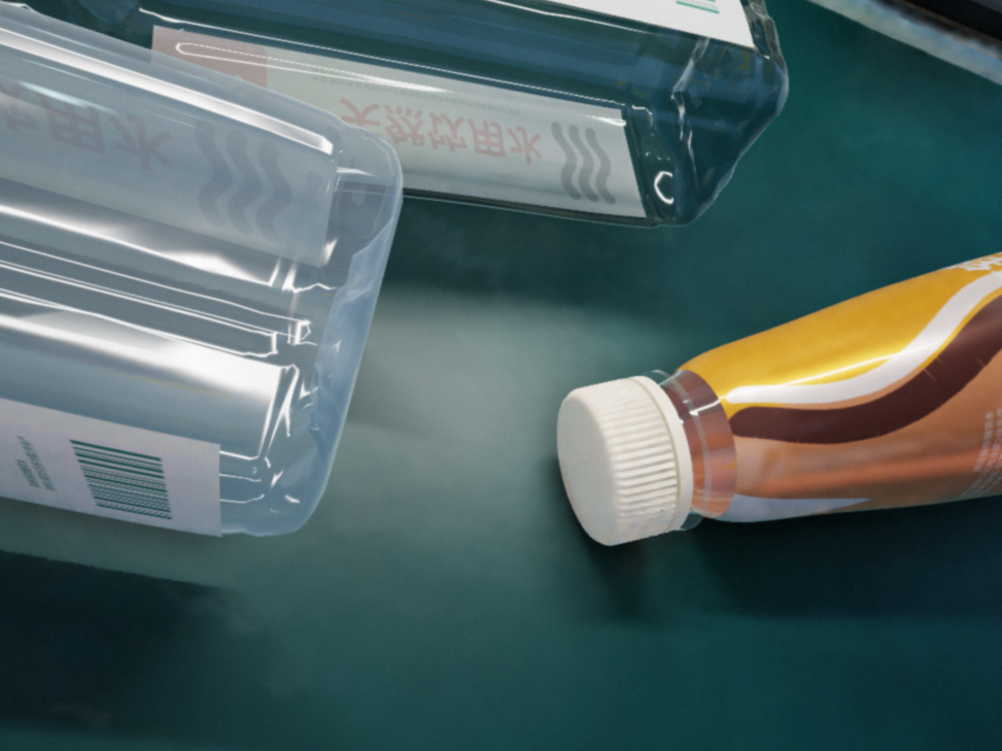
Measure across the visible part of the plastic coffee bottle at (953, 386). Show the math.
Physical size ≈ 4.9 cm
Opposite edges: (927, 273), (979, 497)
Size in the image = √((979 - 927)² + (497 - 273)²) = 230 px
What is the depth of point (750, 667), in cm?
16.0
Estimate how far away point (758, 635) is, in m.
0.165
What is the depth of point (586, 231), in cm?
19.8
